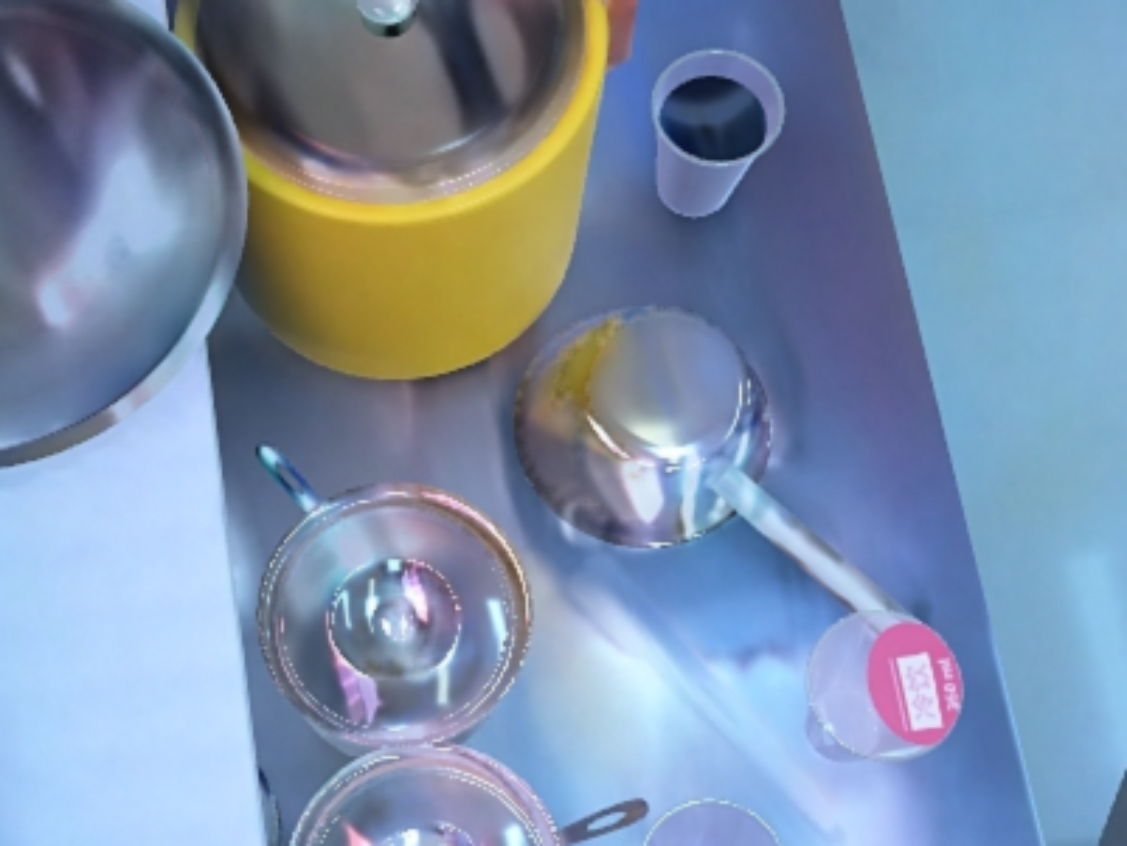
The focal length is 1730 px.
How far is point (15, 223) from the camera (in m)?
1.03
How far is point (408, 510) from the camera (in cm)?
114.6
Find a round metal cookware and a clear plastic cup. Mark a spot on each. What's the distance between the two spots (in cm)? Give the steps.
Round metal cookware: at (71, 265), depth ≈ 102.1 cm
Clear plastic cup: at (909, 673), depth ≈ 111.7 cm
Offset in the image plane ≈ 57.7 cm
Depth offset = 111.7 − 102.1 = 9.6 cm
Distance = √(offset in the image plane² + depth offset²) = √(57.7² + 9.6²) = 58.5 cm
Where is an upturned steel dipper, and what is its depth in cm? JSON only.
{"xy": [639, 389], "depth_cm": 121.3}
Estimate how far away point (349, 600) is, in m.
1.12
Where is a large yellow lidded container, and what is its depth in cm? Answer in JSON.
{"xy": [470, 248], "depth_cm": 111.0}
